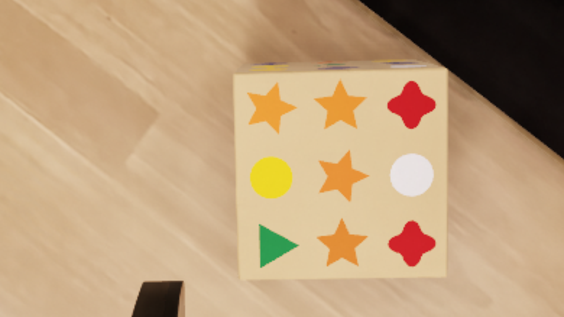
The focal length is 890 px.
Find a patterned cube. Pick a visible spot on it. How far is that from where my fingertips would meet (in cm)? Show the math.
Where the fingertips would meet: pixel (416, 305), depth ≈ 16.9 cm
Patterned cube: pixel (379, 148), depth ≈ 23.6 cm
Forward = object depth - fingertip depth = 23.6 - 16.9 = 6.7 cm
Right of the fingertips ≈ 0.5 cm
Down from the fingertips ≈ -2.8 cm
Straight-line distance = √(forward² + right² + down²) = √(6.7² + 0.5² + (-2.8)²) = 7.3 cm
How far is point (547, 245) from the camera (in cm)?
29.4
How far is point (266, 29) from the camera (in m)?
0.29
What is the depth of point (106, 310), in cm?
30.4
